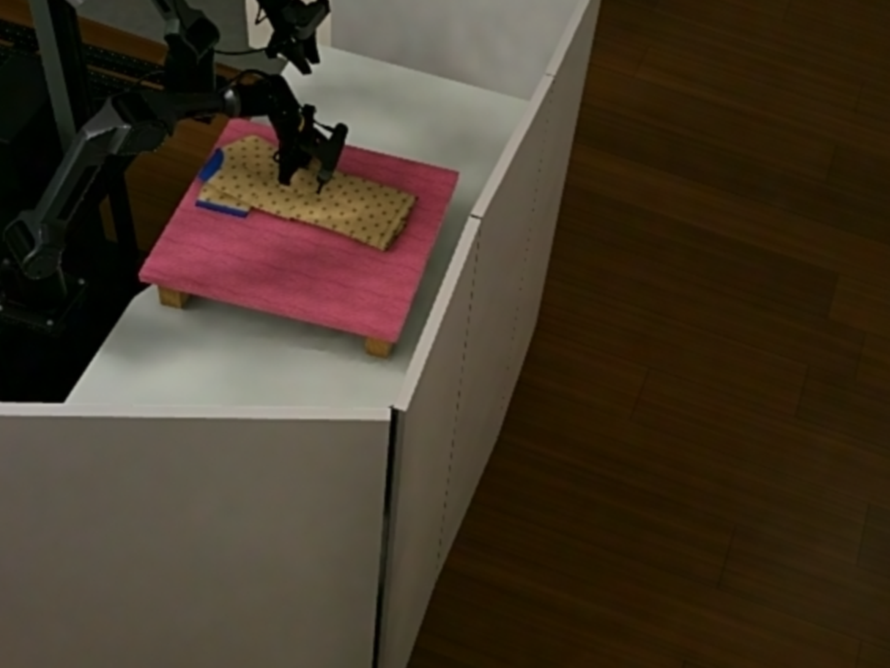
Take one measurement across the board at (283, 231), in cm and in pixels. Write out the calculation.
Actual size ≈ 47.0 cm
Edge pixels: (179, 206), (425, 266)
Apparent size = √((425 - 179)² + (266 - 206)²) = 253 px
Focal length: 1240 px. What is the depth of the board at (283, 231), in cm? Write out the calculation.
Depth = focal length × actual size / apparent size = 1240 × 47.0 / 253 = 230.4 cm
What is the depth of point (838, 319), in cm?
355.1
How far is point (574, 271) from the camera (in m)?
3.51
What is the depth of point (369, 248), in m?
2.31
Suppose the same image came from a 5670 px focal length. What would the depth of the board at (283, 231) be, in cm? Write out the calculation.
Depth = focal length × actual size / apparent size = 5670 × 47.0 / 253 = 1053.3 cm
